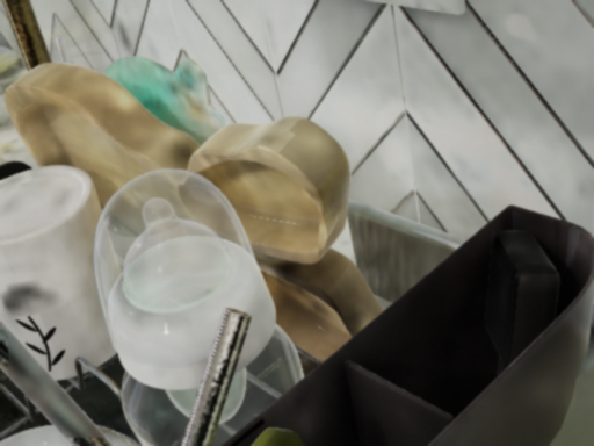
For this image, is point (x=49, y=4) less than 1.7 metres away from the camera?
Yes

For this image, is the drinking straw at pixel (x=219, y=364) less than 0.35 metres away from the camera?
Yes

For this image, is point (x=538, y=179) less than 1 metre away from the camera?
Yes

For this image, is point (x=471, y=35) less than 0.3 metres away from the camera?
No

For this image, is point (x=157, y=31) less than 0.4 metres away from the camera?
No

